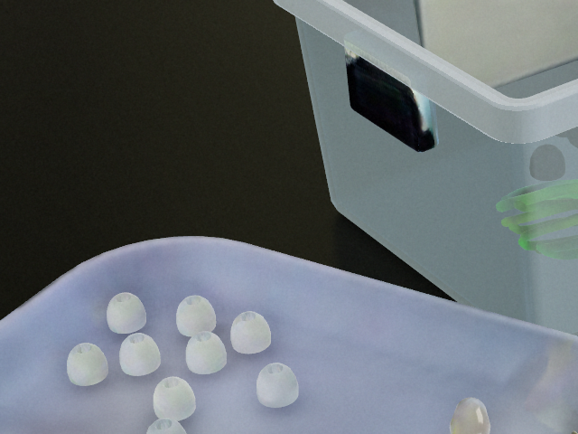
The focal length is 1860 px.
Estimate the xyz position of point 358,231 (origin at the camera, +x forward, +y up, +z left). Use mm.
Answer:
(534, -4, -20)

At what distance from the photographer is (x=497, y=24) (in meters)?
0.551

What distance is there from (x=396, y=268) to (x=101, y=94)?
159mm

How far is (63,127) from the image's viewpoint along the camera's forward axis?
61.2 cm

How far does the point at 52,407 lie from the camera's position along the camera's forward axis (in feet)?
1.548

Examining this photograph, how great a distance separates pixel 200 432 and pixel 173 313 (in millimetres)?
55

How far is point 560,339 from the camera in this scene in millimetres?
448

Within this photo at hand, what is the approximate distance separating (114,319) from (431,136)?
0.324ft

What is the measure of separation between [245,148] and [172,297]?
9.1cm

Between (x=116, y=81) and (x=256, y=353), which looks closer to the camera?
(x=256, y=353)

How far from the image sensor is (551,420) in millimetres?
445

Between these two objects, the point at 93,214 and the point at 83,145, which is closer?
the point at 93,214

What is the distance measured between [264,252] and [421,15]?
9.0 cm

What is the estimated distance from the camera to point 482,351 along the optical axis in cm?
46.0

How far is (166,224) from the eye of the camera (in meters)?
0.550

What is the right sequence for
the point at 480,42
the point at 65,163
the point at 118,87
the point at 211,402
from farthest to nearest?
the point at 118,87, the point at 65,163, the point at 480,42, the point at 211,402

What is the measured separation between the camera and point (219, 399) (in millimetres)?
467

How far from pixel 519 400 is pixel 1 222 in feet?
0.607

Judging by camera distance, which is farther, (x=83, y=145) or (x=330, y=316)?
(x=83, y=145)

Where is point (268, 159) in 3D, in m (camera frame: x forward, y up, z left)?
(0.578, 0.018, 0.006)

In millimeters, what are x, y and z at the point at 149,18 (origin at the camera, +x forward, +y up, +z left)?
(681, 73, 51)

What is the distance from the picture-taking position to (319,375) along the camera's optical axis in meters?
0.471

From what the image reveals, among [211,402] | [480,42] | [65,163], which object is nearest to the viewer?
[211,402]
